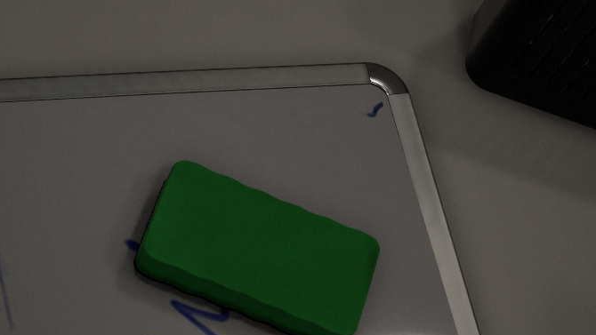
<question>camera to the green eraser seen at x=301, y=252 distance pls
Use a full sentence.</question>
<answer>In this image, the depth of the green eraser seen at x=301, y=252 is roughly 74.8 cm.</answer>
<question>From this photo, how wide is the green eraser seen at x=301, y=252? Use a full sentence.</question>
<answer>The green eraser seen at x=301, y=252 measures 5.7 cm across.</answer>
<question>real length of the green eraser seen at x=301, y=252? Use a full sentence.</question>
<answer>Lengthwise, the green eraser seen at x=301, y=252 comes in at around 10.5 cm.</answer>
